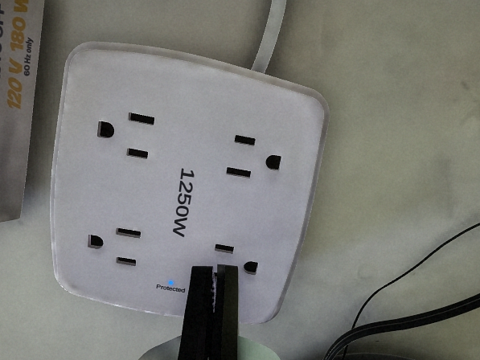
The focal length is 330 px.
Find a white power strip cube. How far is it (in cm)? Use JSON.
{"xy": [222, 169], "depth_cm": 12.3}
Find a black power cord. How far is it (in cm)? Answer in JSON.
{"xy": [436, 316], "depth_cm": 14.9}
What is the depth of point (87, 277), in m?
0.135
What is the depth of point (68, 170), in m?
0.123
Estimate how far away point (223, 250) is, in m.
0.134
